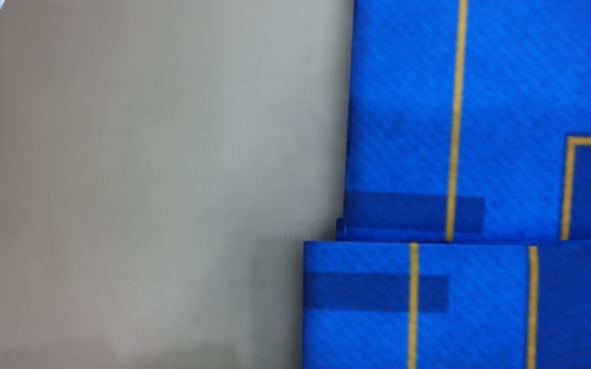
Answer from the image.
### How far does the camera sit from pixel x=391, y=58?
7.2 in.

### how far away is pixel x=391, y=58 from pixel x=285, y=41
1.2 in.

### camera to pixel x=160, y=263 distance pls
7.6 in.

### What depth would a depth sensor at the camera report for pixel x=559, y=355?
6.9 in.

